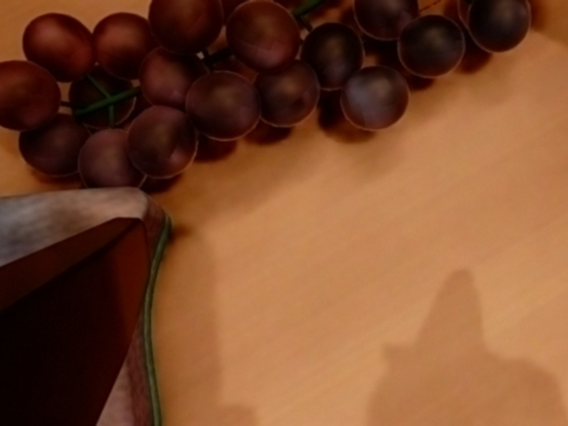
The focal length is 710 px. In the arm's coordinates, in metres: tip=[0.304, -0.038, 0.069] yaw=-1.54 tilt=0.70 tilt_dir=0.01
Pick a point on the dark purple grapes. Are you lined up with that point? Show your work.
Dark purple grapes: pixel (65, 44)
Spot straight below the gripper: (395, 307)
Offset right in the image ≈ -0.079 m
Offset up in the image ≈ 0.055 m
Image right, in the arm's axes = (cos(yaw), sin(yaw)) = (cos(-1.54), sin(-1.54)) = (0.031, -1.000)
Image up, in the arm's axes = (-sin(yaw), cos(yaw)) = (1.000, 0.031)
Move = offset right × image right + offset up × image up = -0.079 × (0.031, -1.000) + 0.055 × (1.000, 0.031) = (0.053, 0.081) m
Target = tip + move = (0.304, -0.038) + (0.053, 0.081) = (0.357, 0.043) m
Distance to move = √(0.053² + 0.081²) = 0.097 m
Lined up (within 0.02 m)? 0.097 ≥ 0.02, so no
